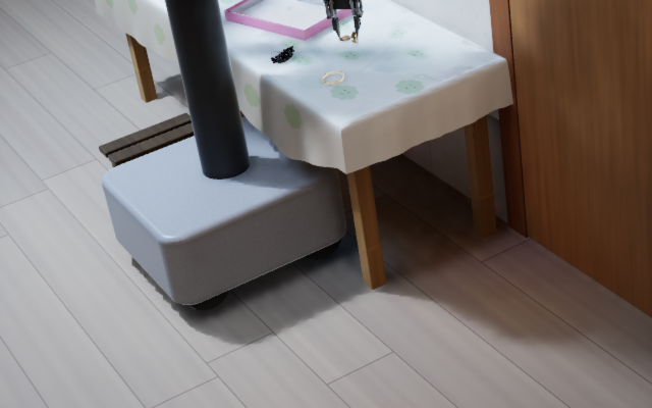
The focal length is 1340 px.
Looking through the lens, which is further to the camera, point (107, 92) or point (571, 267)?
point (107, 92)

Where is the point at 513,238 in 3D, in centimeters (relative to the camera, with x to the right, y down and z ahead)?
(50.1, 9.1, 356.5)

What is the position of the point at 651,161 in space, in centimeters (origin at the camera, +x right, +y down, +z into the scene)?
(71.8, -9.3, 295.4)

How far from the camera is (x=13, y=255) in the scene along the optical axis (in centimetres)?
385.5

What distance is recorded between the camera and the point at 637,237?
311.2 cm

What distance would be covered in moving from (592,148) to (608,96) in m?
0.174

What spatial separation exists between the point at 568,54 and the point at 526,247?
639mm

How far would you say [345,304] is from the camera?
134.54 inches

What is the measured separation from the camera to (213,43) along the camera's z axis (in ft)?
10.915

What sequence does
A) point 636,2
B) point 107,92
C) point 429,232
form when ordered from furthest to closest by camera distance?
point 107,92, point 429,232, point 636,2

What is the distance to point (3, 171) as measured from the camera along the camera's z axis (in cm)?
430.5

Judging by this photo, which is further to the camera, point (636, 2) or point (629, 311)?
point (629, 311)

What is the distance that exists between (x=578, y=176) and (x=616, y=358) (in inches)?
17.75

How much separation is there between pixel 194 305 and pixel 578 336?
967mm

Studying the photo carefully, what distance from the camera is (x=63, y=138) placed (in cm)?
444.9

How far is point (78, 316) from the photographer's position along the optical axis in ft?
11.622

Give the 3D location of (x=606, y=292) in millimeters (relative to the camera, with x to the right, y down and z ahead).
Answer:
(693, 218, 3305)

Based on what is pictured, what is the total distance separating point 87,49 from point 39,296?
5.365 ft

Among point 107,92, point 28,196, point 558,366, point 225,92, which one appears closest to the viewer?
point 558,366

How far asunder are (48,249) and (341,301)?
949 mm

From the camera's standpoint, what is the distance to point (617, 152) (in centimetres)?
305.2

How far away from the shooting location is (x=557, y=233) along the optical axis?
3.414 m

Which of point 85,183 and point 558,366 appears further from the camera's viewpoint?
point 85,183
